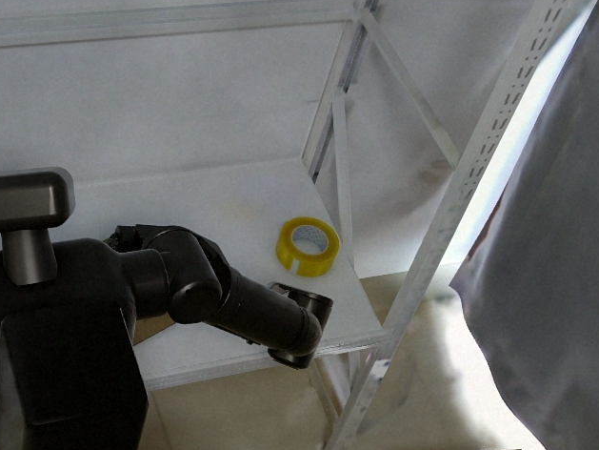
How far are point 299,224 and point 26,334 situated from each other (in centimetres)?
114.0

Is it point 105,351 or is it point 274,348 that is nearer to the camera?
point 105,351

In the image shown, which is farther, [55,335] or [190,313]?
[190,313]

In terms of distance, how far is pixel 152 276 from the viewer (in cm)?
165.7

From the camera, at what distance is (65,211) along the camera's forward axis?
1.563 metres

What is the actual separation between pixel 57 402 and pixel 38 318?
12.0cm

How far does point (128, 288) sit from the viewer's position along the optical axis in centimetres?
162.8

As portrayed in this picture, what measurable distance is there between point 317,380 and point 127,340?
4.727 feet

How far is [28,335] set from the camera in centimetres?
140.2

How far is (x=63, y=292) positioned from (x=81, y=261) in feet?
0.204

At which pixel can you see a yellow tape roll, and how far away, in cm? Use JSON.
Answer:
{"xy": [323, 234], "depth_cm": 248.7}

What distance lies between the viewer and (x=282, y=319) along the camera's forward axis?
5.950ft

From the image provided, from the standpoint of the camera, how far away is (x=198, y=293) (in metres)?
1.664

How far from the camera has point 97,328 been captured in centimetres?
143.1

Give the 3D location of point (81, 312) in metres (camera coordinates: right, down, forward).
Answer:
(-0.269, 0.107, 1.441)

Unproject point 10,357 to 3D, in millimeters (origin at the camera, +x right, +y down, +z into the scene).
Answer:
(-342, 157, 1384)

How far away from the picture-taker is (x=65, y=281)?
158.5cm

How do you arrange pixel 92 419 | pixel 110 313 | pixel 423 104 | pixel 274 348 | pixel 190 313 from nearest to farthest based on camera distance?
pixel 92 419, pixel 110 313, pixel 190 313, pixel 274 348, pixel 423 104
